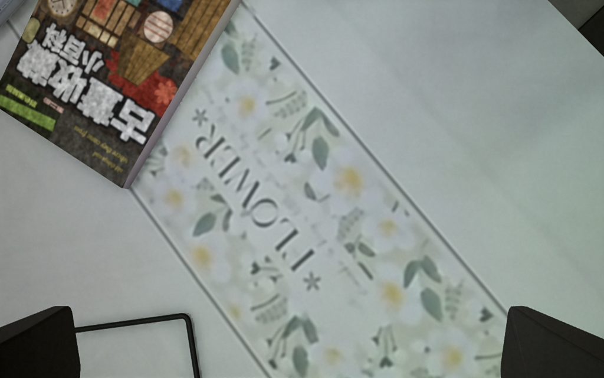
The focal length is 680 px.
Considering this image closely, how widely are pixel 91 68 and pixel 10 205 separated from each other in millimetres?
138

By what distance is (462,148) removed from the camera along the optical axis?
449 mm

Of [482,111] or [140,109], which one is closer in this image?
[482,111]

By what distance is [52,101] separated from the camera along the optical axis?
1.743 ft

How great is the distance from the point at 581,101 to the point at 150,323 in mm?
344

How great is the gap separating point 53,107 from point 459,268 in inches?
12.97

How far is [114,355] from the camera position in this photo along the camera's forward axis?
53.1 centimetres

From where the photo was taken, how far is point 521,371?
4.24 inches

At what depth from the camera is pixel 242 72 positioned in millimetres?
499

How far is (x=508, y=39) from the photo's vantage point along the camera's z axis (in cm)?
44.1

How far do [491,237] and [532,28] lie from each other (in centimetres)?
13.6

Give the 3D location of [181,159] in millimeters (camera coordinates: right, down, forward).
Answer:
(-90, -22, 514)

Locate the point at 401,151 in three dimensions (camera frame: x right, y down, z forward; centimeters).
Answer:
(6.7, -2.5, 46.2)

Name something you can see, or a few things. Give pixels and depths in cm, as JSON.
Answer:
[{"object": "black wire display rack", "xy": [142, 320], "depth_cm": 51.8}]

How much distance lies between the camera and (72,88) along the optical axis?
52.7 cm

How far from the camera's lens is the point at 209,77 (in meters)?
0.507

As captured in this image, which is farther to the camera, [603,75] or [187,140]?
[187,140]

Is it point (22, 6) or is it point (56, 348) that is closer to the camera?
point (56, 348)
